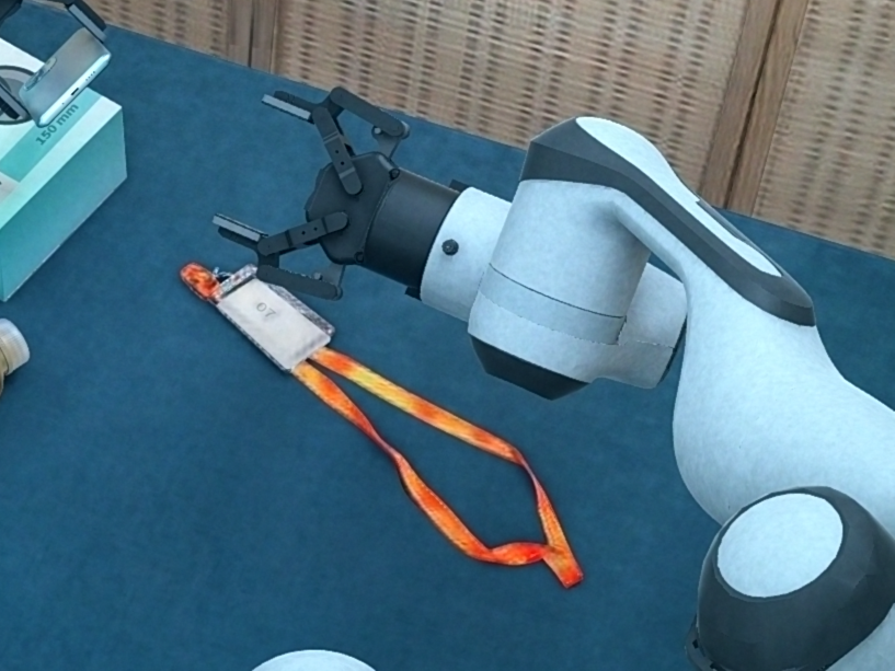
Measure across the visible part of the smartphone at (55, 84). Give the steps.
True size ≈ 7.4 cm
Endpoints: (28, 112), (99, 41)
Size in pixels = √((99 − 28)² + (112 − 41)²) = 100 px
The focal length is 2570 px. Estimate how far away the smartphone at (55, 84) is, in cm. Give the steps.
Depth = focal length × true size ÷ size in pixels = 2570 × 7.4 ÷ 100 = 190.2 cm
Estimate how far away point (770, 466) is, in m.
1.434
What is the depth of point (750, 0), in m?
2.436
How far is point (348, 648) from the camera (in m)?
1.922
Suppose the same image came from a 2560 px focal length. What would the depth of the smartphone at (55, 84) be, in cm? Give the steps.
Depth = focal length × true size ÷ size in pixels = 2560 × 7.4 ÷ 100 = 189.4 cm
